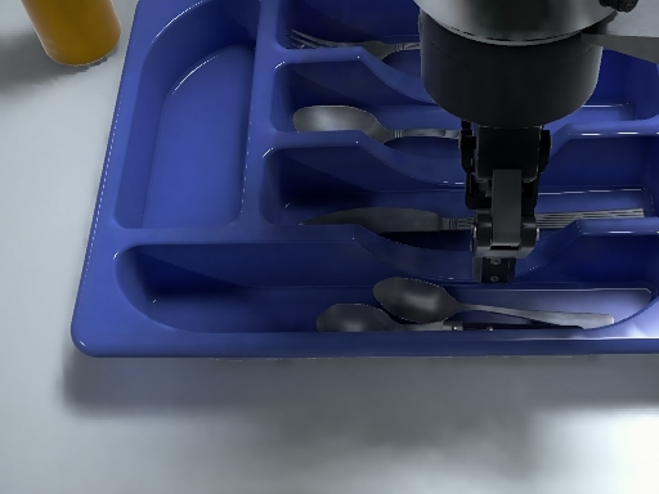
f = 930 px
Give me the range from the camera to the steel teaspoon near <399, 295>. Reply in plain English.
53.3 centimetres or so.
Tell me the distance from the camera to the spot at <555, 315>. Reply in plain English.
The spot at <555, 315> sits about 52.1 centimetres away.
How far would I have to move to get from the steel teaspoon near <399, 295> to the spot at <218, 444> in a straight line? Reply in plain English.
Close to 13.2 centimetres.
The spot at <391, 118> — depth? Reply in plain English.
Looks like 61.3 centimetres.
What's the camera depth reading for the spot at <171, 436>? Reply in plain English.
About 50.8 centimetres.
I want to know how far the spot at <218, 444> is from the camera. Reply in plain English.
50.3 centimetres.
Which is closer to where the photo was taken from, the spot at <243, 111> or the spot at <418, 278>? Reply in plain English.
The closer one is the spot at <418, 278>.
